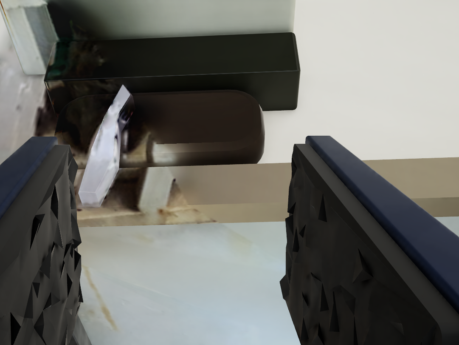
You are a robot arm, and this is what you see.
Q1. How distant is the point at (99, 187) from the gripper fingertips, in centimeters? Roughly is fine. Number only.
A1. 43

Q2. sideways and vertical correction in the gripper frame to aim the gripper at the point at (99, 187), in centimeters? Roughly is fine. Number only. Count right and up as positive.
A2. -7, -13

